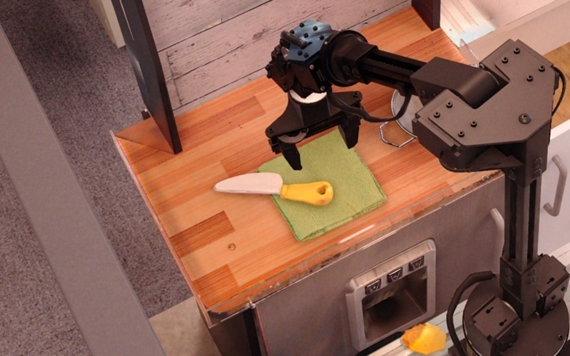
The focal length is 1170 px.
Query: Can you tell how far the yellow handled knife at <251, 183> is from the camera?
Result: 127 centimeters
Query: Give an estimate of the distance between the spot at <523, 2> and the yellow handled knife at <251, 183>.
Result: 39 centimeters
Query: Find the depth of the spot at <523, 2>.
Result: 137 centimeters
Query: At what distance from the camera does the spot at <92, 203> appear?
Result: 194 centimeters
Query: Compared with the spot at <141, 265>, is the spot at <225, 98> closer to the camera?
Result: yep
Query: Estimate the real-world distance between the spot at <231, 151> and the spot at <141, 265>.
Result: 61 centimeters
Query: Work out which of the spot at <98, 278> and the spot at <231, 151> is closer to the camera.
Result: the spot at <98, 278>
